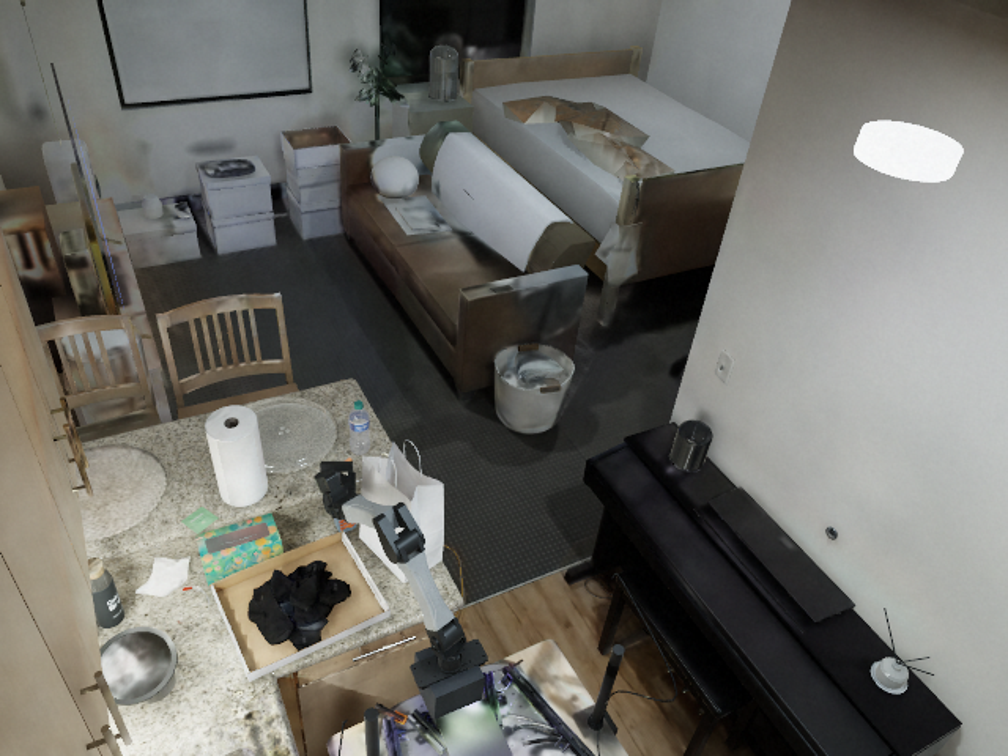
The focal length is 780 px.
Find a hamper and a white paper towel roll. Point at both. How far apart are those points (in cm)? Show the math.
Hamper: at (552, 402), depth: about 401.2 cm
White paper towel roll: at (244, 481), depth: about 227.9 cm
Offset across the image: about 102.1 cm
Depth offset = 401.2 - 227.9 = 173.3 cm
Straight-line distance = sqrt(offset across the image^2 + depth offset^2) = sqrt(102.1^2 + 173.3^2) = 201.1 cm
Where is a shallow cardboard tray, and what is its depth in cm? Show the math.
Pixel: (353, 569)
Edges: (230, 633), (366, 569)
Size in pixels = sqrt((366 - 230)^2 + (633 - 569)^2) = 150 px
Physical size: about 40.7 cm
Distance = focal length * physical size / size in pixels = 780 * 40.7 / 150 = 211.6 cm
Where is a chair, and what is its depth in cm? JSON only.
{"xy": [104, 430], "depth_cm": 296.1}
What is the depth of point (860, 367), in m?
2.25
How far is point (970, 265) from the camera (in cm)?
189.0
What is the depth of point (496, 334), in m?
4.06
